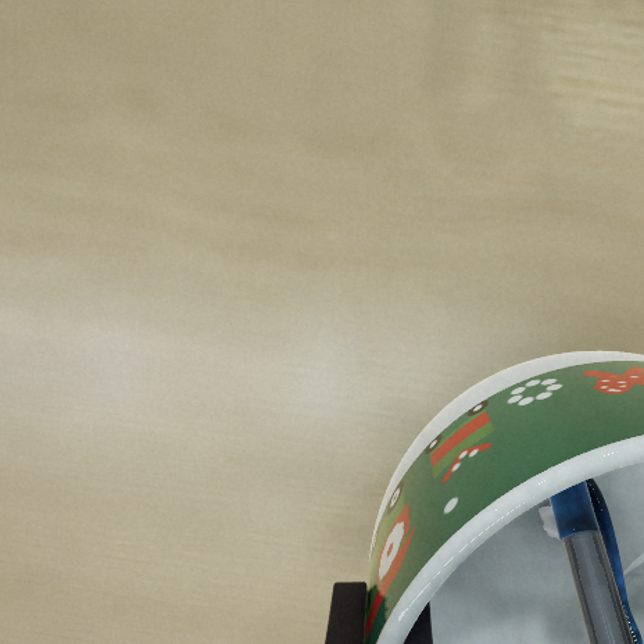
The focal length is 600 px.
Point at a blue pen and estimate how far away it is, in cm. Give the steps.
Position in the image: (597, 601)
Edges: (574, 583), (622, 569)
Size in pixels = √((622 - 574)² + (583 - 569)²) = 50 px
True size ≈ 1.3 cm
Depth = focal length · true size / size in pixels = 600 · 1.3 / 50 = 15.6 cm
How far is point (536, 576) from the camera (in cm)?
19.2
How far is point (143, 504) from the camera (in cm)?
22.4
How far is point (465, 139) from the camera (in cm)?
19.2
